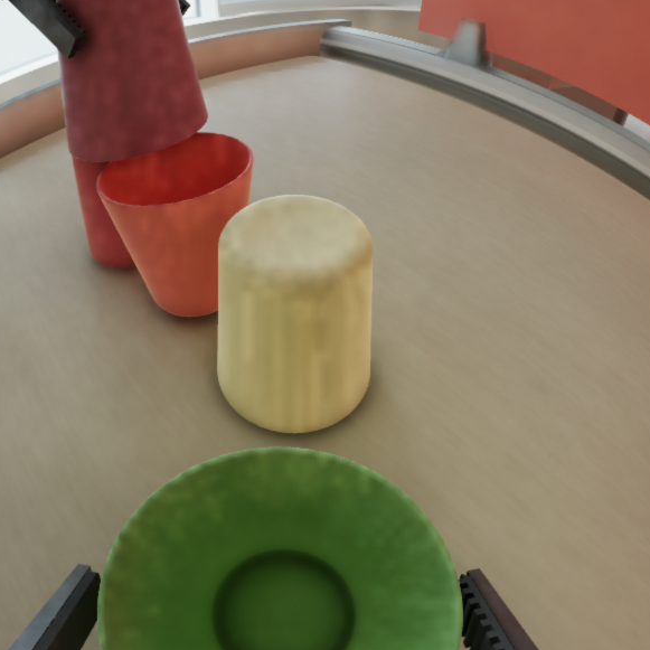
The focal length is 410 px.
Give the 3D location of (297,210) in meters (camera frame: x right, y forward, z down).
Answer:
(-0.010, 0.152, -0.043)

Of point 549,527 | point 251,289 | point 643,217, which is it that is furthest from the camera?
point 643,217

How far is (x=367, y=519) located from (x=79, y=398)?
16.0 cm

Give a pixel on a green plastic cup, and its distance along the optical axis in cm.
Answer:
(237, 585), 13.3 cm

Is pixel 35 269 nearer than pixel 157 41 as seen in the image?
No

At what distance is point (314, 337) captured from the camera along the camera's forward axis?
14.3 cm

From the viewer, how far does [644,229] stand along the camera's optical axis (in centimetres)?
34.1

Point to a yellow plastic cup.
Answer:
(304, 330)

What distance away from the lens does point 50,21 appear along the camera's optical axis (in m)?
0.107

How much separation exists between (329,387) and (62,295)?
18.7 cm

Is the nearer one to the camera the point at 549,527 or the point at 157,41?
the point at 157,41

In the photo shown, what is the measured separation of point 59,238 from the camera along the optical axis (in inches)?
10.45

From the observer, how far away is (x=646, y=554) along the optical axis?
0.143m

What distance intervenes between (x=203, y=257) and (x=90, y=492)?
4.76 inches

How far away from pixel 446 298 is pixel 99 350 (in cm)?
20.6

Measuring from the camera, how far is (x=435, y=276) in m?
0.258

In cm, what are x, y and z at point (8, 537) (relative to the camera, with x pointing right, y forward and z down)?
(-14.2, 13.0, 9.8)

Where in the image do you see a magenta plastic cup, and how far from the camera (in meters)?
[104,114], 0.145 meters

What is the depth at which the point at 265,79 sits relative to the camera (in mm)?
523

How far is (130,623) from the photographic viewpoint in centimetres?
6.9
